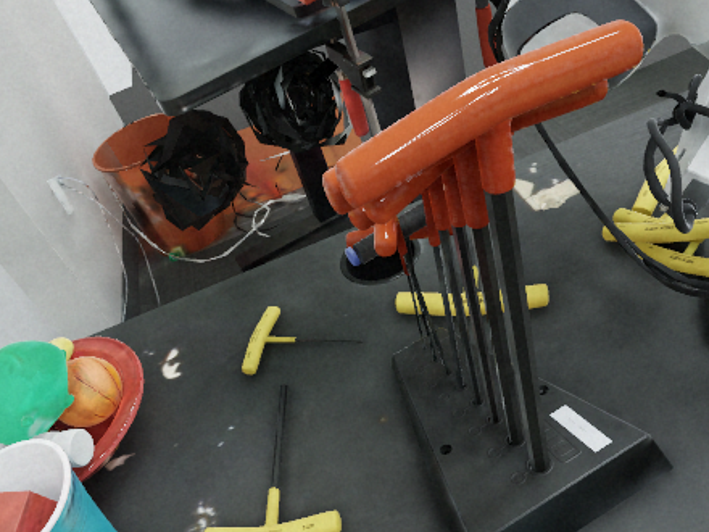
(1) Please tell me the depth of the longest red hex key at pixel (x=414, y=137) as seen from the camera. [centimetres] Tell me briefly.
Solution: Roughly 24.0cm.
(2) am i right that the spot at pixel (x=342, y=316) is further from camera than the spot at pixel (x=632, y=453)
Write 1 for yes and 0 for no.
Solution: 1
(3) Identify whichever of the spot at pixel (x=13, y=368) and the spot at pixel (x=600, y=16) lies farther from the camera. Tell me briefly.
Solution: Farther: the spot at pixel (x=13, y=368)
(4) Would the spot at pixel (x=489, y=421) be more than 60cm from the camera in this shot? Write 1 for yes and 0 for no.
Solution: 0
